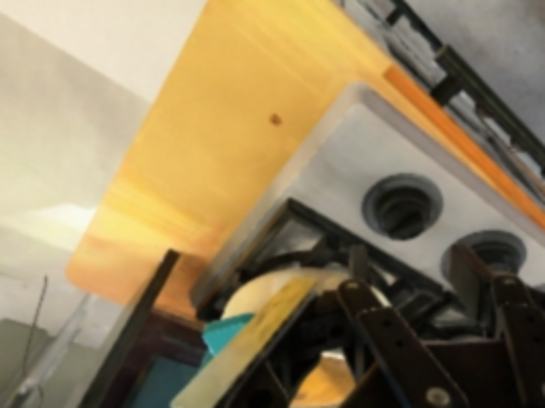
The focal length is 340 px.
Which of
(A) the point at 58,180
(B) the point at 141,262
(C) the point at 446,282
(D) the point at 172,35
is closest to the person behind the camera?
(C) the point at 446,282

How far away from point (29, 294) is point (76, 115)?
0.820 m

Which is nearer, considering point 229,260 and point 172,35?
point 229,260

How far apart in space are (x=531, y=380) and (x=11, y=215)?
134.5 centimetres

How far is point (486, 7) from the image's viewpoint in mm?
581

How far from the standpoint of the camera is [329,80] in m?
0.177

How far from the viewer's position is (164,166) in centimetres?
23.1

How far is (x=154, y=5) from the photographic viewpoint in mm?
734

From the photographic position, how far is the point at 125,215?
0.263 meters

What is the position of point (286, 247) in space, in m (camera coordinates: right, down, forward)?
(0.014, 0.030, 0.235)

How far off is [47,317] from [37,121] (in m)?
0.876

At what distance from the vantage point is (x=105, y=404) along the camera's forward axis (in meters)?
0.266

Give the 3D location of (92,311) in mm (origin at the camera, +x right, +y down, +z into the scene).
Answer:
(-618, 400, 1446)

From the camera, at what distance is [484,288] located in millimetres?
116

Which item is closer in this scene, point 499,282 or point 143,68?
point 499,282

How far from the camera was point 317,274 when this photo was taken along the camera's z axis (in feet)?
0.651

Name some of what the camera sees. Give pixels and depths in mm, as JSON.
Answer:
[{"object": "stove knob", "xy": [405, 219], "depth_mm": 181}]

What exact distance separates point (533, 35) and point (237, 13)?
0.726 metres
